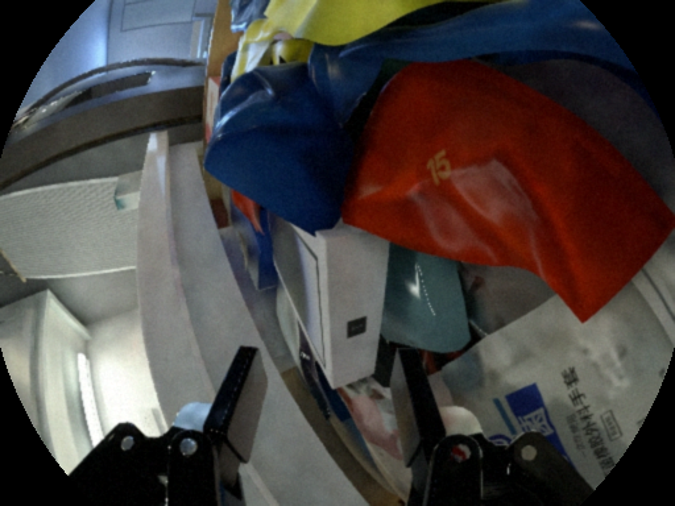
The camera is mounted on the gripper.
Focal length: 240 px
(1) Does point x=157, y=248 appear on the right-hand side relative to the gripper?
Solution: no
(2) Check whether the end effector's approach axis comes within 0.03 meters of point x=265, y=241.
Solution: no
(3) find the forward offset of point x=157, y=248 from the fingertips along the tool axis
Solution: 11.5 centimeters
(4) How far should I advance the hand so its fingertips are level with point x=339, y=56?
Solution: 1.4 centimeters
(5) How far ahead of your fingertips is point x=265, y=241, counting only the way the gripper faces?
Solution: 17.1 centimeters
